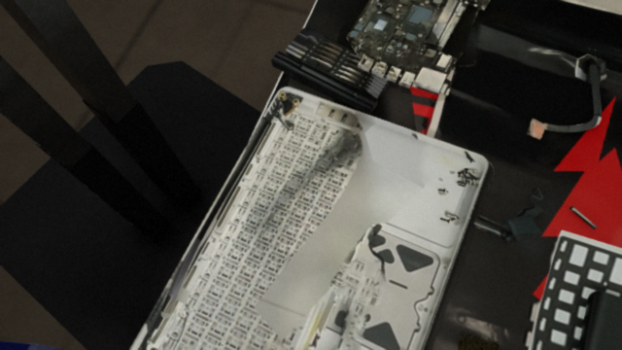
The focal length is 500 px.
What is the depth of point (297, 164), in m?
0.52
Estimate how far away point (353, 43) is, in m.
0.58
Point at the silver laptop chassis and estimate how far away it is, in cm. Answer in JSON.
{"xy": [337, 226], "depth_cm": 48.8}
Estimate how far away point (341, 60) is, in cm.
57.7
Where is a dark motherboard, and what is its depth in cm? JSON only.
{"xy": [390, 26], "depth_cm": 58.6}
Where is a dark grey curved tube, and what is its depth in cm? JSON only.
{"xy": [592, 68], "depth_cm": 55.2}
